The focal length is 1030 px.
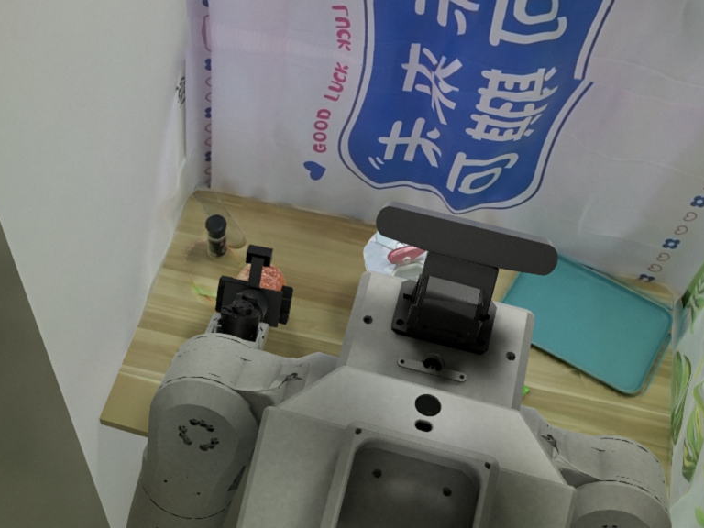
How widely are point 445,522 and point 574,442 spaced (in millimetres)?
270

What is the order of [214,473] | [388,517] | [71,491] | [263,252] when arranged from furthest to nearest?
1. [71,491]
2. [263,252]
3. [214,473]
4. [388,517]

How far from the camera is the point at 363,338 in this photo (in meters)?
1.029

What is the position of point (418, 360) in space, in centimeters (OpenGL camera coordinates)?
(6.6, -9.6, -102.1)

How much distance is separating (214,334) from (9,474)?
1.607m

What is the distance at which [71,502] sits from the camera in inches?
97.22

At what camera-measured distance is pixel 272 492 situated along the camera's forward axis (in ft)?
2.820

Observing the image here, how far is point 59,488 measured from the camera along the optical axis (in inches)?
97.87

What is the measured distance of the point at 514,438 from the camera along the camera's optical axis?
90.2 centimetres

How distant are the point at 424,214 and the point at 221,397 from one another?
281mm

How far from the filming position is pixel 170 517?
1154 mm

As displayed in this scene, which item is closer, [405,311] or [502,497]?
[502,497]

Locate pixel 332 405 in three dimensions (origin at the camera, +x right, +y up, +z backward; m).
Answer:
(-0.017, -0.124, -0.901)

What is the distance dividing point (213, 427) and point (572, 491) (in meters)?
0.383

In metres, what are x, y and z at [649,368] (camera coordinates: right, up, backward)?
(0.557, -0.195, -1.944)

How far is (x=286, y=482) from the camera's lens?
86.3cm

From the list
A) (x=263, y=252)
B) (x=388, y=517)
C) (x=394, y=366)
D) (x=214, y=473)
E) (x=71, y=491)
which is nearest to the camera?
(x=388, y=517)

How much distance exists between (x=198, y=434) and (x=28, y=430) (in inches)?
64.75

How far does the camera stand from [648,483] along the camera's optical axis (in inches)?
41.06

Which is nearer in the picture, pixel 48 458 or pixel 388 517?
pixel 388 517

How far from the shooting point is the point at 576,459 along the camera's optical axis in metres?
1.047

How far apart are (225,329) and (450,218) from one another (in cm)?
72.7
